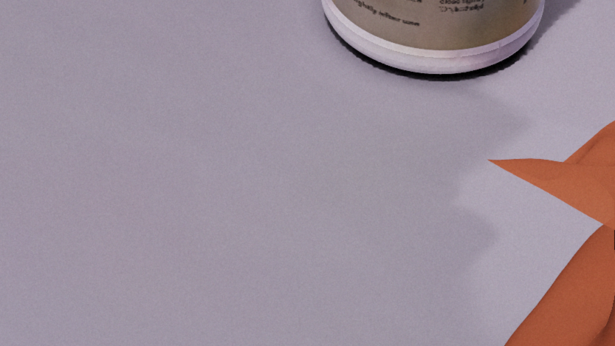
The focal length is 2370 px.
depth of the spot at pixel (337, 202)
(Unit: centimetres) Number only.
54.4
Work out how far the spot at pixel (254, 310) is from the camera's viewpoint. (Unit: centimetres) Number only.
51.8
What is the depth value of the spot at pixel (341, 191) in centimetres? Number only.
54.7
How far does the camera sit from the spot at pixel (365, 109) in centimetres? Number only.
56.8
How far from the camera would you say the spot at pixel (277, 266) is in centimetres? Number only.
52.8
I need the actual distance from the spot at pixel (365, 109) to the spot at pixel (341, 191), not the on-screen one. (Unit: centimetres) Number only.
2.9
